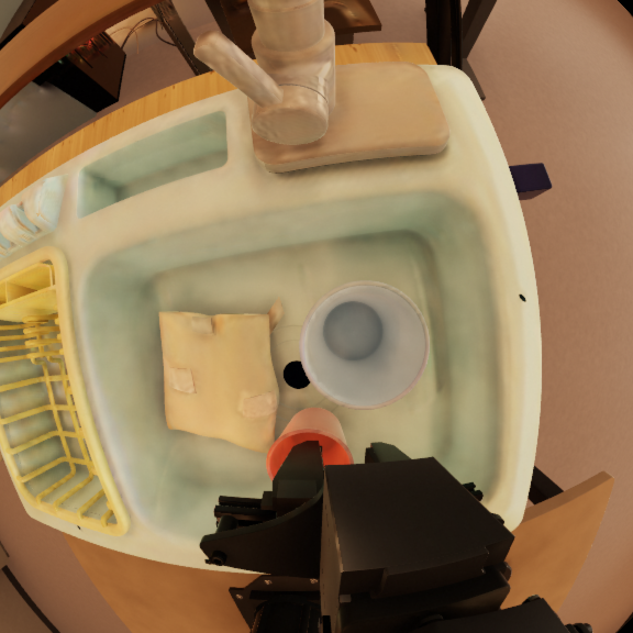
the yellow dish rack at x=28, y=301 distance from viewpoint ... 5 inches
alignment offset from the tool axis to the yellow dish rack at x=28, y=301 ... 8 inches to the left, 3 inches up
the light blue cup at x=355, y=344 vertical misalignment, end effector frame ... 2 inches up
side offset from the gripper to the spot at x=157, y=569 ... 8 inches to the left
lateral and vertical fingertip move to the spot at x=176, y=414 ... 4 inches to the left, 0 inches up
the spot at x=246, y=411 left-right relation to gripper ... left
